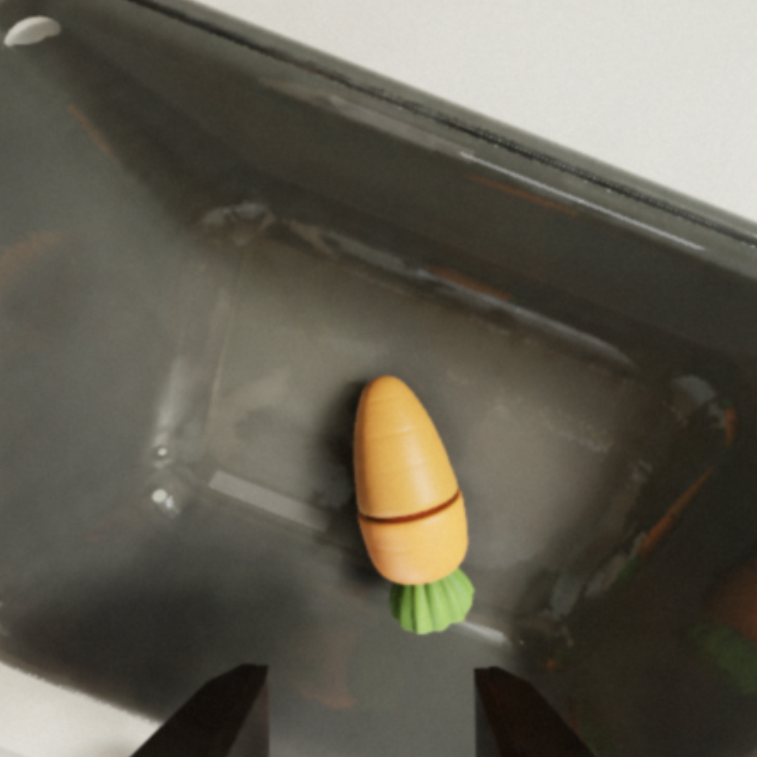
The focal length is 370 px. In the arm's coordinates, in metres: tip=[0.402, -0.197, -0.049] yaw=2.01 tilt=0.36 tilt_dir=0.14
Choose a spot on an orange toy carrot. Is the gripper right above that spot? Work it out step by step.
Orange toy carrot: pixel (403, 452)
Where the gripper would land: (389, 575)
Error right in the image ~ 0.003 m
Error up in the image ~ 0.042 m
Image right, in the arm's axes = (cos(yaw), sin(yaw)) = (cos(2.01), sin(2.01)) = (-0.425, 0.905)
Image up, in the arm's axes = (-sin(yaw), cos(yaw)) = (-0.905, -0.425)
Move = error right * image right + error up * image up = 0.003 * (-0.425, 0.905) + 0.042 * (-0.905, -0.425) = (-0.039, -0.015) m
Target = tip + move = (0.402, -0.197) + (-0.039, -0.015) = (0.363, -0.212) m
Distance to move = sqrt((-0.039)**2 + (-0.015)**2) = 0.042 m
Lined up (within 0.02 m)? 0.042 >= 0.02, so no
